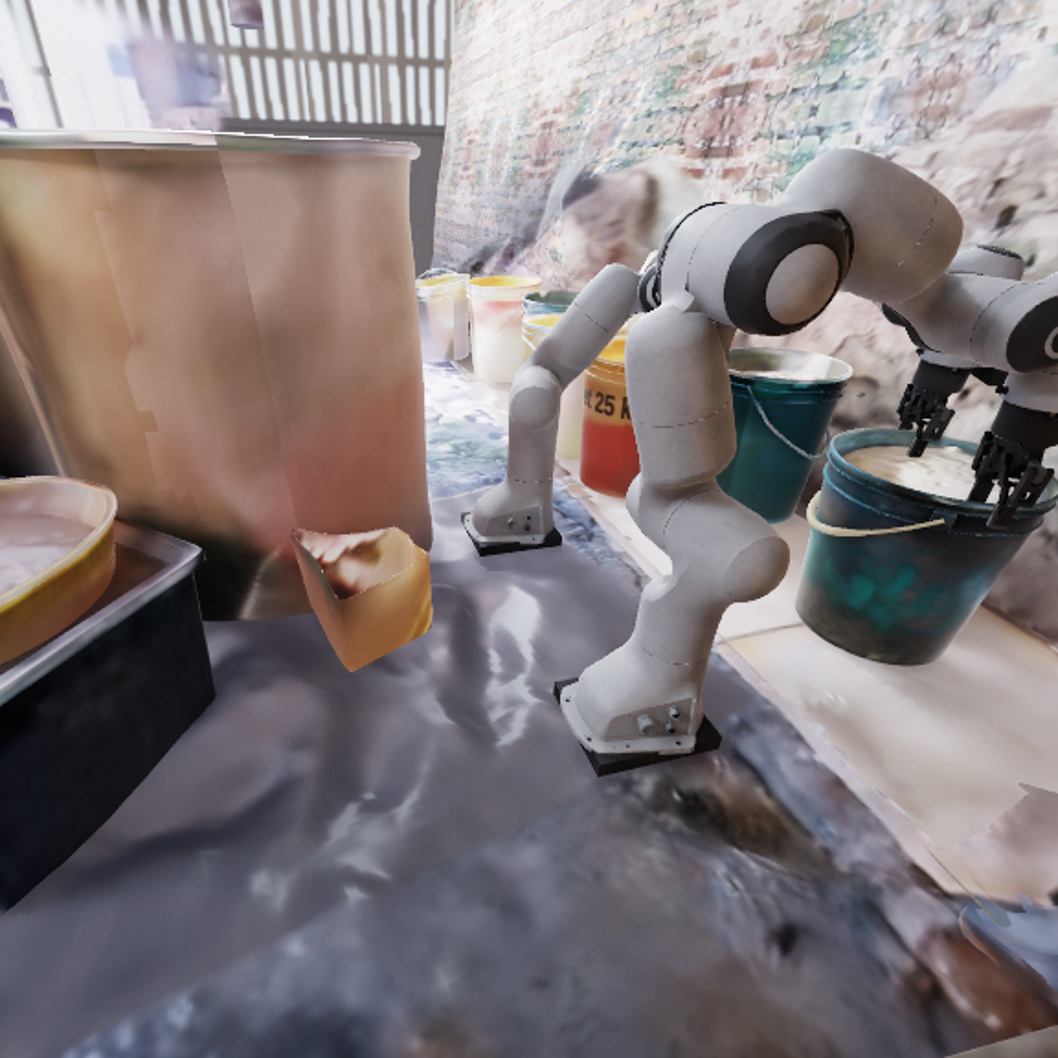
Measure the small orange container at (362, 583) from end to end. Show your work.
Physical span ~ 23.5 cm
Edge pixels: (310, 603), (429, 567)
Apparent span = sqrt((429 - 310)**2 + (603 - 567)**2) = 124 px
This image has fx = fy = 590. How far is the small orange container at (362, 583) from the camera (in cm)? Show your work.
Depth = focal length * physical span / apparent span = 590 * 23.5 / 124 = 111.8 cm
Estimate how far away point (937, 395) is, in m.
1.025
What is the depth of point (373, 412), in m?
1.114
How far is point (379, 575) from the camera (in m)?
1.191
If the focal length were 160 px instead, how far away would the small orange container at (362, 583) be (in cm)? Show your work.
Depth = focal length * physical span / apparent span = 160 * 23.5 / 124 = 30.3 cm
